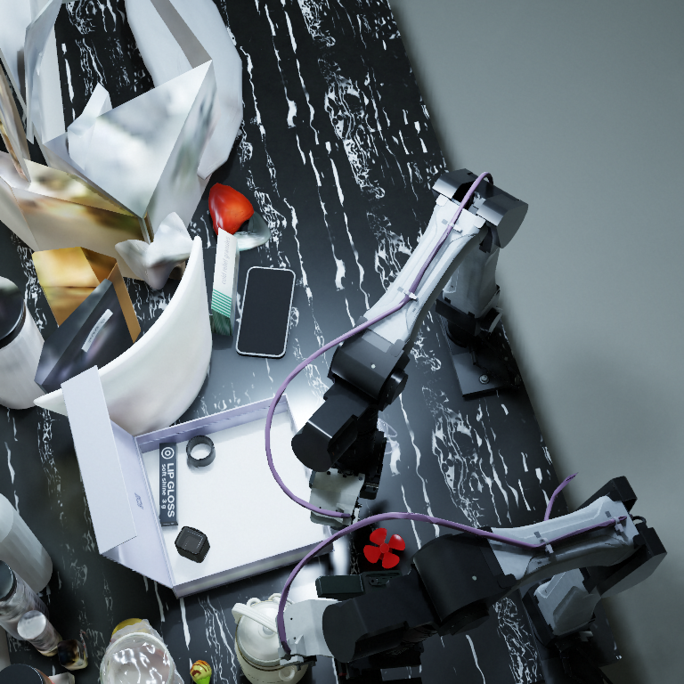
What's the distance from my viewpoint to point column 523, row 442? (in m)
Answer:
The depth is 1.88m.
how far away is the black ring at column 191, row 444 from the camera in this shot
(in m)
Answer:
Close to 1.86m.
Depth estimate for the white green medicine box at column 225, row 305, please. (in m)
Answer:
Maybe 1.89m.
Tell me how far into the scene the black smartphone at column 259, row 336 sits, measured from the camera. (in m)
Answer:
I'd say 1.95m.
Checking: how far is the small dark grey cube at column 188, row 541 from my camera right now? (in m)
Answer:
That's 1.77m.
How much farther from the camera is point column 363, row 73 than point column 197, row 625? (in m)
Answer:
Roughly 0.39m farther from the camera.
